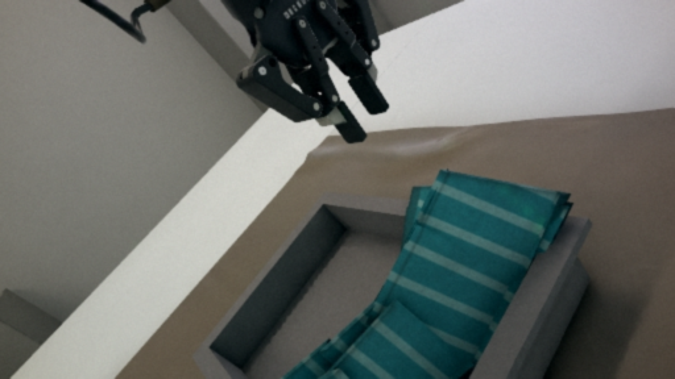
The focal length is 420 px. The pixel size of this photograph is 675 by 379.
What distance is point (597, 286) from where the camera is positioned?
32.5 centimetres

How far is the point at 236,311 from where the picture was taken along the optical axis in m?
0.533

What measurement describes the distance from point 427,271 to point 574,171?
21.9cm

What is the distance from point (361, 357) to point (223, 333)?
27.5 centimetres

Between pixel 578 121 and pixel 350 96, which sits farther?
pixel 350 96

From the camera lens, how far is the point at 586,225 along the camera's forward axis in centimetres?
29.9

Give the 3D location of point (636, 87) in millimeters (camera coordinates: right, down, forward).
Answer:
(319, -109, 451)

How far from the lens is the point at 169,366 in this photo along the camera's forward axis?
0.676m

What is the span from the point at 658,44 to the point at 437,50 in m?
0.476

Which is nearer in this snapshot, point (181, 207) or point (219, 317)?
point (219, 317)

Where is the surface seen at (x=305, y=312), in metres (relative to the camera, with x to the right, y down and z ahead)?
(-0.041, 0.156, 0.536)

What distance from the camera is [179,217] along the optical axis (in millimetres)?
1317

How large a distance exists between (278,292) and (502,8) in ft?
2.295

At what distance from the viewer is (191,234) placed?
3.637 feet

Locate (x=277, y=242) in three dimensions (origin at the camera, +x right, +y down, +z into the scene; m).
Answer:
(-0.105, 0.094, 0.741)

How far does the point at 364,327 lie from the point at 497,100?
431mm

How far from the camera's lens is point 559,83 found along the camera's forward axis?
54.3 cm

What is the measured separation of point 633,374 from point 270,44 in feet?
1.053

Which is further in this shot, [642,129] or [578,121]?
[578,121]

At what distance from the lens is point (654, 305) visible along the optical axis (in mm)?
291

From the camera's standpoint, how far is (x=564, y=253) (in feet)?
0.960

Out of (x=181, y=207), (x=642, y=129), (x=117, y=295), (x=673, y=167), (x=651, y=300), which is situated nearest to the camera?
(x=651, y=300)

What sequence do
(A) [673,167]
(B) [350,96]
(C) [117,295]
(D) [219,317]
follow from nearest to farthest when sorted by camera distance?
(A) [673,167] < (D) [219,317] < (B) [350,96] < (C) [117,295]
